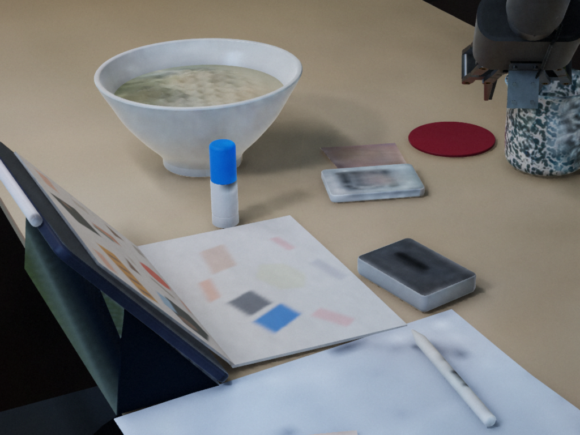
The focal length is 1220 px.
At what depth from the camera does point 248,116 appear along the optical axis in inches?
45.51

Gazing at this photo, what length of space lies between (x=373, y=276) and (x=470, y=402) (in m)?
0.193

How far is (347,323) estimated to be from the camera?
96.5 cm

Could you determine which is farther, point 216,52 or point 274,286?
point 216,52

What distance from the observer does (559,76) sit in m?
1.118

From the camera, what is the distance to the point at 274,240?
43.07 inches

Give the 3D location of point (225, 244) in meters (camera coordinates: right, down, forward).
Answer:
(-0.058, 0.024, 1.087)

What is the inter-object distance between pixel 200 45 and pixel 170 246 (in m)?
0.305

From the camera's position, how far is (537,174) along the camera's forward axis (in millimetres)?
1211

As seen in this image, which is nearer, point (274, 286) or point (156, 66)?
point (274, 286)

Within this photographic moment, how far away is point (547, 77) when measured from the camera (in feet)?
3.690

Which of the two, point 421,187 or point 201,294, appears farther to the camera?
point 421,187

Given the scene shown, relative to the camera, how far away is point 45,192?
92.4cm

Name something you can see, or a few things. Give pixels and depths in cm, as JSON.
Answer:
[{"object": "open booklet", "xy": [235, 315], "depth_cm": 97.5}, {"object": "red round coaster", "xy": [457, 143], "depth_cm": 128.4}, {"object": "small gray box", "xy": [413, 282], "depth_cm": 99.4}, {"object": "white stylus", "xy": [26, 208], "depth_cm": 82.8}, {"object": "flat whitish box", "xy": [395, 182], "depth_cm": 118.8}, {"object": "white bowl", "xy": [245, 81], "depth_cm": 123.9}]

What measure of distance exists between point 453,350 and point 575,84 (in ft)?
1.368

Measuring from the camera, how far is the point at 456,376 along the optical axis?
34.70 inches

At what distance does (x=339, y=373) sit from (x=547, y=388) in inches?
5.96

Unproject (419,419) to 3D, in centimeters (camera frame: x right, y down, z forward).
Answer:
(9.0, 14.1, 85.2)
